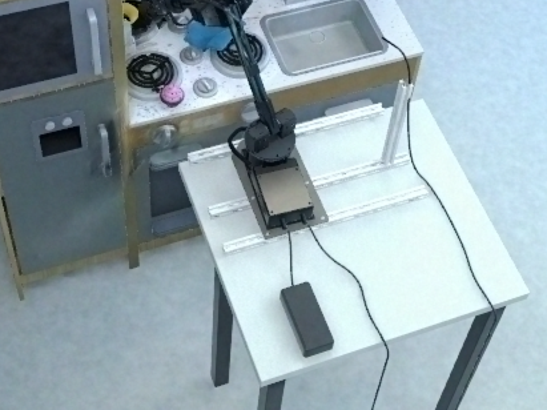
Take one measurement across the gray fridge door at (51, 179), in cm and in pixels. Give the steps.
Real size ≈ 25.5 cm
Edge pixels: (2, 191), (120, 164)
Apparent size = √((120 − 2)² + (191 − 164)²) = 121 px
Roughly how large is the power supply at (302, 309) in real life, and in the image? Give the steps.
Real size ≈ 13.0 cm
Edge pixels: (293, 286), (320, 352)
Apparent size = √((320 − 293)² + (352 − 286)²) = 71 px
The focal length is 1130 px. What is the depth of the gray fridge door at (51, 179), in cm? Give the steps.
Distance from the camera = focal length × real size / apparent size = 1130 × 25.5 / 121 = 238.1 cm
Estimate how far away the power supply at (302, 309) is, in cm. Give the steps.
Distance from the camera = focal length × real size / apparent size = 1130 × 13.0 / 71 = 206.9 cm
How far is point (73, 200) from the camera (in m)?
2.51
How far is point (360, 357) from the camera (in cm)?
274.3
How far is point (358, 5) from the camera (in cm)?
264.7
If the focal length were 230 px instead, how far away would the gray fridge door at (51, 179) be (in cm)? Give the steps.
Distance from the camera = focal length × real size / apparent size = 230 × 25.5 / 121 = 48.5 cm
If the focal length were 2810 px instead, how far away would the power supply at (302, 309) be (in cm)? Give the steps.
Distance from the camera = focal length × real size / apparent size = 2810 × 13.0 / 71 = 514.5 cm
